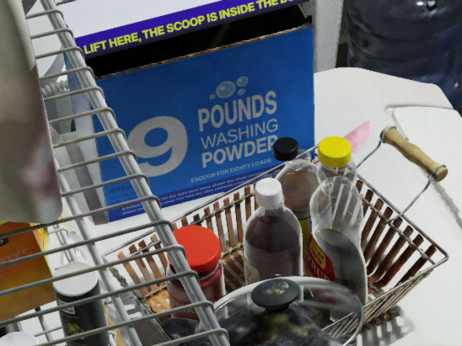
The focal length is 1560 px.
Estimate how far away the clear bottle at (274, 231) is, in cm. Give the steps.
True size ≈ 6.6 cm
Edge pixels: (243, 231), (301, 231)
Size in the image = 301 - 243 = 58 px
Distance = focal length * true size / size in the image = 1560 * 6.6 / 58 = 177.5 cm
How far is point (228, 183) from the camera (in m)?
2.015
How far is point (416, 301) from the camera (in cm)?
187.0
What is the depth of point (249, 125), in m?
1.953
